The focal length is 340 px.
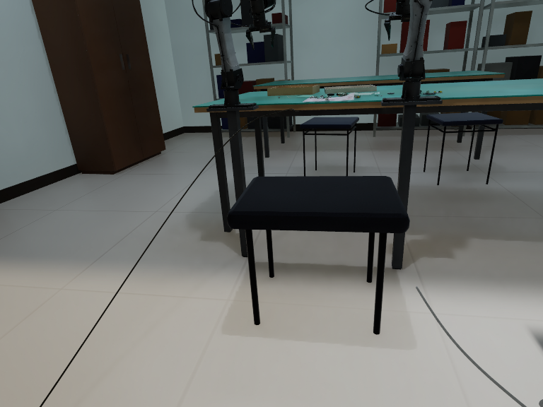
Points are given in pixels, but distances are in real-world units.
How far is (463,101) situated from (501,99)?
0.13 meters

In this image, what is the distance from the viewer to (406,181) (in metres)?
1.41

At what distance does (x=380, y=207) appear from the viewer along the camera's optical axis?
1.06m

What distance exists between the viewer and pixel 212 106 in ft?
4.84

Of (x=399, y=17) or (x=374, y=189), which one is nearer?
(x=374, y=189)

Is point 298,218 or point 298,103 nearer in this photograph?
point 298,218

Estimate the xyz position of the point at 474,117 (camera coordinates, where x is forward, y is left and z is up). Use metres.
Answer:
(2.444, -1.443, 0.610)

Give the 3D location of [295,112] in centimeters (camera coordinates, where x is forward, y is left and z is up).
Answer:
(167.0, -11.8, 44.1)

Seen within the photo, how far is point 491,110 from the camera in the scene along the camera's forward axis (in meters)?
1.45

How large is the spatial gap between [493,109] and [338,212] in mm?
939

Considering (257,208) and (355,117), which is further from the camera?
(355,117)

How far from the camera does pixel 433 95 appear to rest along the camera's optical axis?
1520mm

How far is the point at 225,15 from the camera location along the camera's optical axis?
131.3 centimetres

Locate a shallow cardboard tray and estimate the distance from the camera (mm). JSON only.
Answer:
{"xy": [363, 88], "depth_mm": 1885}

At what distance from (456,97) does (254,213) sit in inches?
37.82

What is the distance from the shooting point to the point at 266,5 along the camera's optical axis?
1534 mm

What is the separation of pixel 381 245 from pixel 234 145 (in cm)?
78.8

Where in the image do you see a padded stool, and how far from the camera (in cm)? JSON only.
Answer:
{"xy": [300, 203], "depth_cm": 112.3}

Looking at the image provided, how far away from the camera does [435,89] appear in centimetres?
177.6
